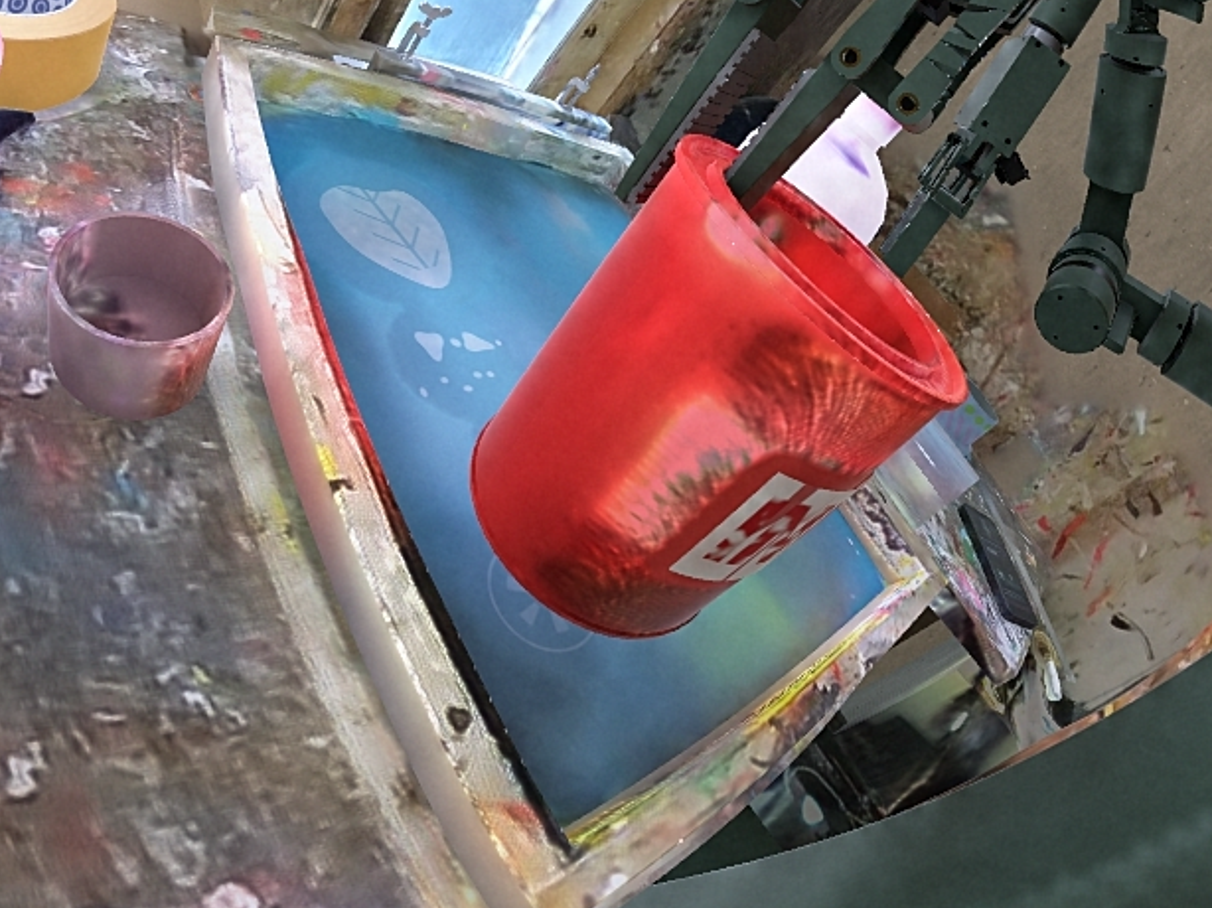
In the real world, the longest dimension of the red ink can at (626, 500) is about 16.8 cm.
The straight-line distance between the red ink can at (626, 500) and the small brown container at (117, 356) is 19.3 cm.
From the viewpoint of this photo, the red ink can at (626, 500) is 18.7 cm away.
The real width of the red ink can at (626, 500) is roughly 9.8 cm.
